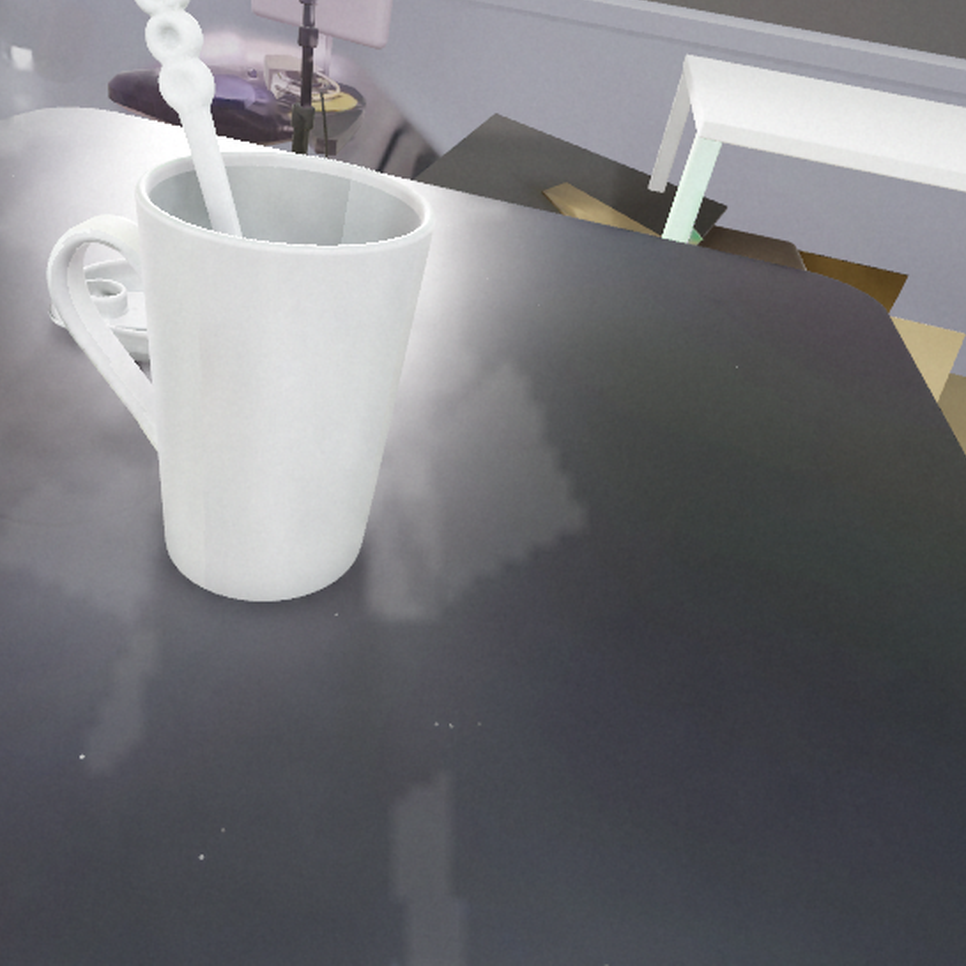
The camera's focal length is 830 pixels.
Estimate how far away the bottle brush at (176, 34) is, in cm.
23.7
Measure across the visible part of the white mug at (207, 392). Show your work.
Actual size ≈ 13.7 cm
Edges: (170, 557), (262, 152)
Size in the image = √((262 − 170)² + (557 − 152)²) = 415 px
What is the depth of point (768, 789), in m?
0.24
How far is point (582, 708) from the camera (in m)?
0.26
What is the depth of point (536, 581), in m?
0.30
